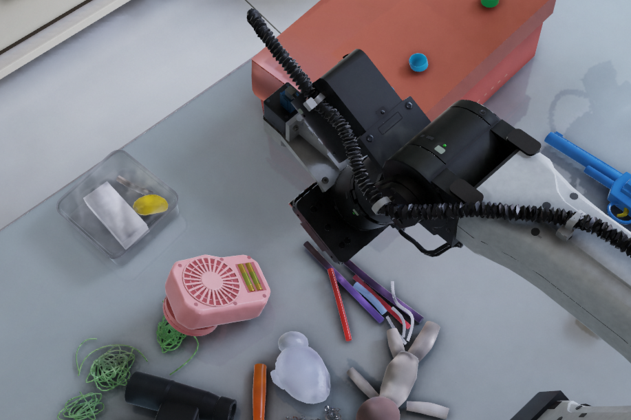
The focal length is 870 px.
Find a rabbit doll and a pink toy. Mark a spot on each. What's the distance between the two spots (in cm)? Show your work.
Rabbit doll: pixel (376, 410), depth ≈ 90.6 cm
Pink toy: pixel (204, 303), depth ≈ 95.1 cm
Gap across the image ≈ 21.1 cm
Depth gap = 95.1 - 90.6 = 4.5 cm
Straight-line distance = √(gap across the image² + depth gap²) = √(21.1² + 4.5²) = 21.6 cm
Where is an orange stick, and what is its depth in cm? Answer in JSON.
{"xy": [259, 392], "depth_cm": 96.0}
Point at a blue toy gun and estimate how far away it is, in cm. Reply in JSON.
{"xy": [627, 190], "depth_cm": 99.0}
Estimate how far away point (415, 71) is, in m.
1.00
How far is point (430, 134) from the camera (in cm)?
55.7
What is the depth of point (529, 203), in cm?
52.0
